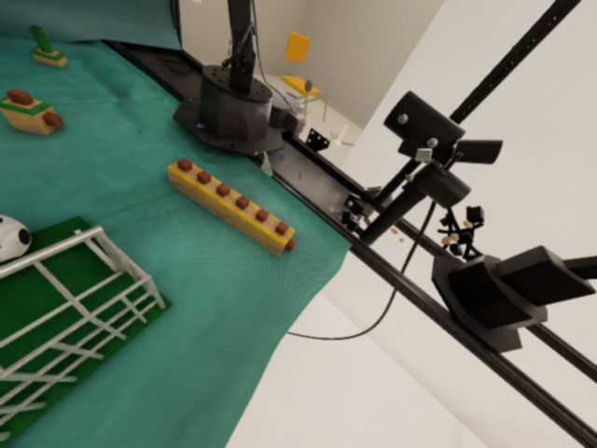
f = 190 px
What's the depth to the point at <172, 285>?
0.198 m.

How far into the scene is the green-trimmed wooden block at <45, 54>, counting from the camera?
0.328 m.

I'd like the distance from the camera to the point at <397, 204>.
0.287 m.

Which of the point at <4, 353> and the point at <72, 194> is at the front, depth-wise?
The point at <4, 353>.

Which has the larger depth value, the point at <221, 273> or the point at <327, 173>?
The point at <327, 173>.

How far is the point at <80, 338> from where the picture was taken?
0.149 m.

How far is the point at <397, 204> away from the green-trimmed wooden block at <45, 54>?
0.653 m.

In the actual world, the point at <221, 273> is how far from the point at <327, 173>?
0.340 m.

